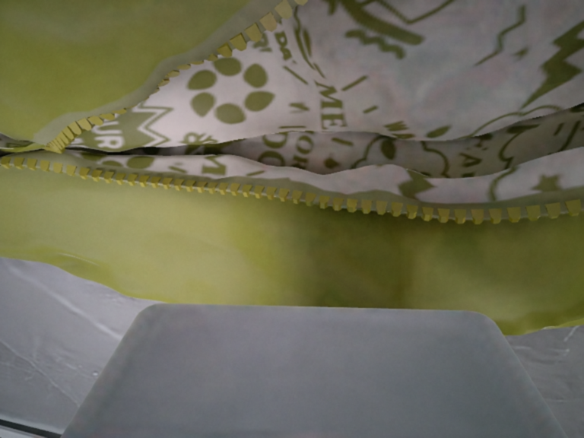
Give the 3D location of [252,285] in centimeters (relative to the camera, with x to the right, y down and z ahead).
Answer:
(-1.7, 2.9, 16.7)

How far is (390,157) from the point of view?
0.148 meters

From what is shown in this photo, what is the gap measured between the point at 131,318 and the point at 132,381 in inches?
5.81

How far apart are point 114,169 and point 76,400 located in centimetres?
15.0

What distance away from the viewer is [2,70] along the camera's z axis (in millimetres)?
104

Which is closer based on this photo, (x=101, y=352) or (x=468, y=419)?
(x=468, y=419)

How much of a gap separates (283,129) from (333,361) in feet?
0.338

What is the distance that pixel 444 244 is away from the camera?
0.427 ft

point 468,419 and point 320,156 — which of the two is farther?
point 320,156

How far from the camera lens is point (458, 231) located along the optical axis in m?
0.127

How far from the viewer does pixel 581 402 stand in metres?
0.204

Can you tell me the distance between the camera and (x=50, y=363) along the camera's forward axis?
0.684 ft

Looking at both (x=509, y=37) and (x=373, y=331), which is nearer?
(x=373, y=331)

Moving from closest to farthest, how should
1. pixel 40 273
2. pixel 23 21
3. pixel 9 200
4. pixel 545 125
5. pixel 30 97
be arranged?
pixel 23 21
pixel 30 97
pixel 545 125
pixel 9 200
pixel 40 273

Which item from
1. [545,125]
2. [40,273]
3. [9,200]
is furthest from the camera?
[40,273]

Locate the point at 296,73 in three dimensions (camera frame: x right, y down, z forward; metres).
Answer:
(0.002, -0.056, 0.145)

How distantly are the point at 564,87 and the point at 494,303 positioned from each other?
69mm

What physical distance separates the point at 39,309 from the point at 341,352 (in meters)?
0.192

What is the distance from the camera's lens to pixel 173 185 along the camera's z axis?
0.145m

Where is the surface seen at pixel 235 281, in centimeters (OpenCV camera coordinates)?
(-2.5, 2.8, 16.9)

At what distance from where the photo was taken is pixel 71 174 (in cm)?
14.7

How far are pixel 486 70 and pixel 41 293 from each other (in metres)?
0.218

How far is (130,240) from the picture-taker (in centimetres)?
16.7
